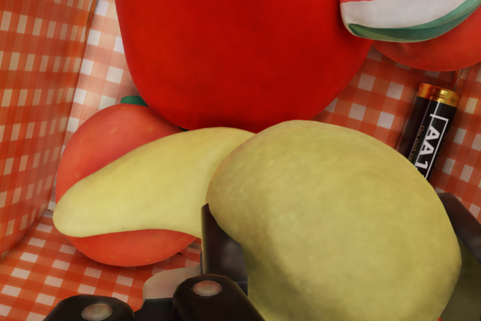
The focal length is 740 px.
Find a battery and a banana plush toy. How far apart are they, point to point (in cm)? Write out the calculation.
Battery: pixel (439, 101), depth ~ 24.8 cm
Banana plush toy: pixel (382, 287), depth ~ 12.6 cm
Gap across the image ~ 7.2 cm
Depth gap = 24.8 - 12.6 = 12.2 cm
Straight-line distance = sqrt(gap across the image**2 + depth gap**2) = sqrt(7.2**2 + 12.2**2) = 14.2 cm
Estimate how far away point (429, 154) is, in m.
0.25
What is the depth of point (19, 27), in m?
0.21
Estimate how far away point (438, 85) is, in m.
0.26
